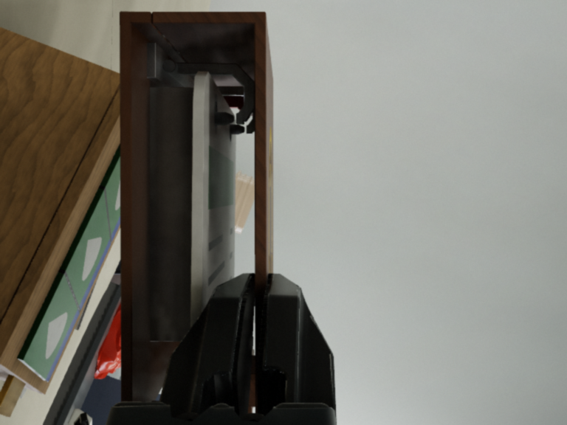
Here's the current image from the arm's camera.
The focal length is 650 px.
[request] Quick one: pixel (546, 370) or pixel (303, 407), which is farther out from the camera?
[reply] Pixel (546, 370).
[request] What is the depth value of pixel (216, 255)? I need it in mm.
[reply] Approx. 206 millimetres.
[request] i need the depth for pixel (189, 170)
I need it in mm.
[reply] Approx. 189 millimetres.
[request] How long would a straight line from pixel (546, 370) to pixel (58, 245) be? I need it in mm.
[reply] Approx. 1778 millimetres.
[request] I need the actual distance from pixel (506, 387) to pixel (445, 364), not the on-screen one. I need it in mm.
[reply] Approx. 205 millimetres.
